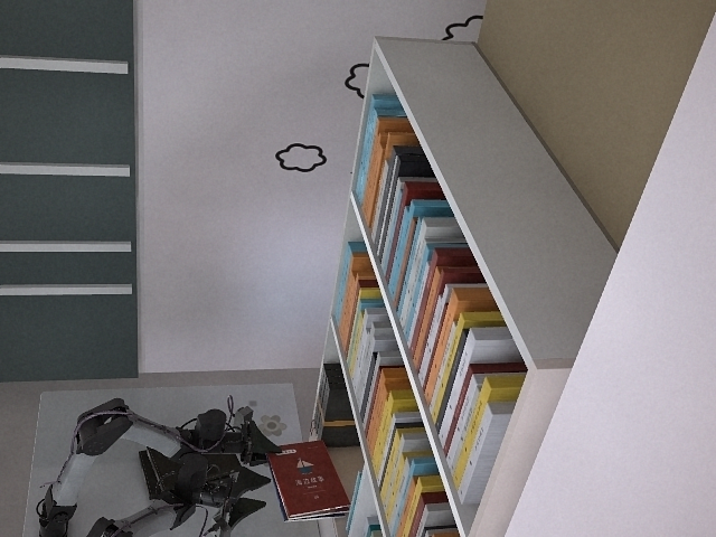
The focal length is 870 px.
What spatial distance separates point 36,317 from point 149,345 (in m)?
0.480

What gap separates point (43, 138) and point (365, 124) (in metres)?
1.546

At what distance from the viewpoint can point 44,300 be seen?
341.8cm

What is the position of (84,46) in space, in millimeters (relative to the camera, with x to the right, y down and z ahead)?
(-890, -722, 2822)

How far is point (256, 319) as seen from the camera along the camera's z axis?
12.227 ft

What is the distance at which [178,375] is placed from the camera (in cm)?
381.4

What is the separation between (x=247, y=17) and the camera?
113.97 inches

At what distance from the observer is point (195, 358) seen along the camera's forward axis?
3800 mm

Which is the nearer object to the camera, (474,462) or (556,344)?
(556,344)

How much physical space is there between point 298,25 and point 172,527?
1.708 m

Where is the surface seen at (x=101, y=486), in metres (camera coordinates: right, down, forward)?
(-0.715, 0.606, 2.416)

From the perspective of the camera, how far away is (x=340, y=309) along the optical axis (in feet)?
7.150

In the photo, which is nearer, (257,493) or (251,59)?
(257,493)

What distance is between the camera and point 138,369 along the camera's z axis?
12.264ft

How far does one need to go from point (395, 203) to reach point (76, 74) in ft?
5.368

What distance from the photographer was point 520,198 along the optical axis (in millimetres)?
1368

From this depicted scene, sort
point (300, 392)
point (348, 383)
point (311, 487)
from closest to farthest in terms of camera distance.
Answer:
point (348, 383) < point (311, 487) < point (300, 392)
